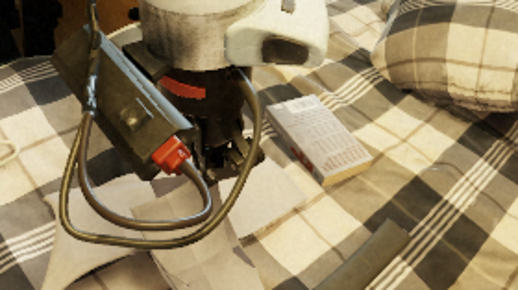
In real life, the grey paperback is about 17.7 cm long.
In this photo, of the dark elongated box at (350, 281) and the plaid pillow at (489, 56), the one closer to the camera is the dark elongated box.
